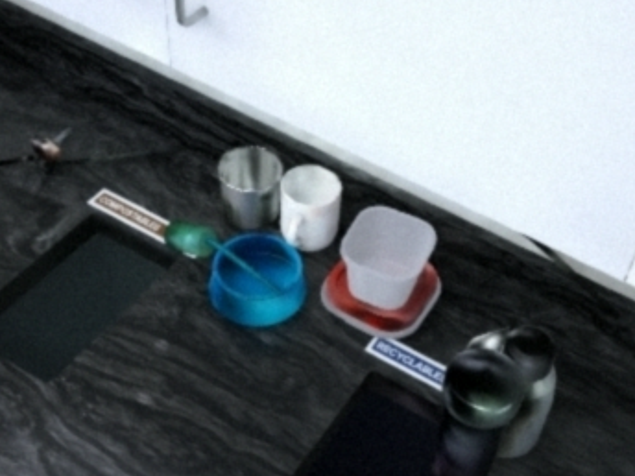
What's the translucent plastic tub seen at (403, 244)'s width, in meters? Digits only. 0.1
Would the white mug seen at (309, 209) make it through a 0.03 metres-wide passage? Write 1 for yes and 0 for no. 0
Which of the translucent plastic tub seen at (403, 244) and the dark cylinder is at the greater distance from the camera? translucent plastic tub
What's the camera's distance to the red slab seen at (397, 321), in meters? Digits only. 1.2
